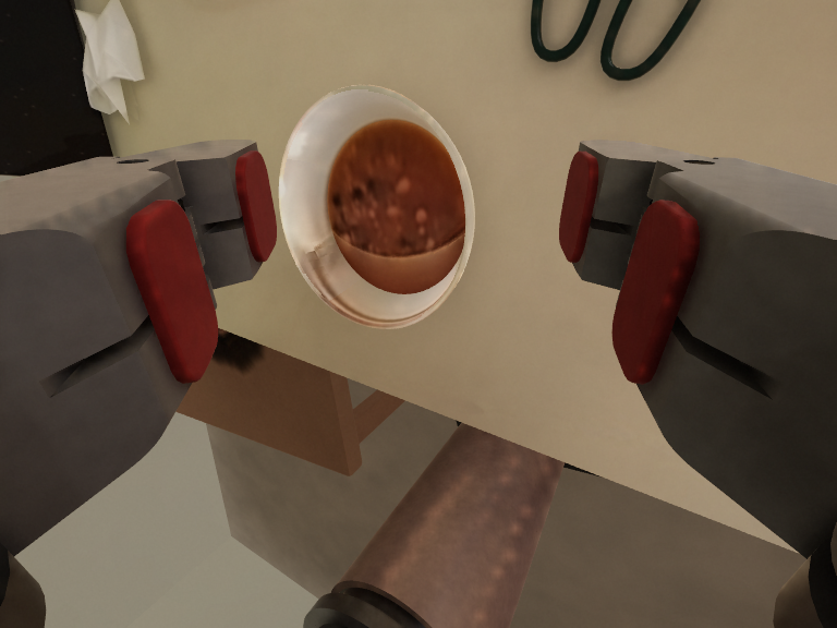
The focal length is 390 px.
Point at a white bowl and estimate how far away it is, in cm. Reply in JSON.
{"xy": [364, 169], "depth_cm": 27.4}
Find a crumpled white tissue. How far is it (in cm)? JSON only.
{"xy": [110, 29], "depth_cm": 39.8}
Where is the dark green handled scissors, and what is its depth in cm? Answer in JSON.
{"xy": [675, 34], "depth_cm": 19.2}
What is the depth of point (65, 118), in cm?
47.3
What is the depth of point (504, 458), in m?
0.467
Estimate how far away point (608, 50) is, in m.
0.207
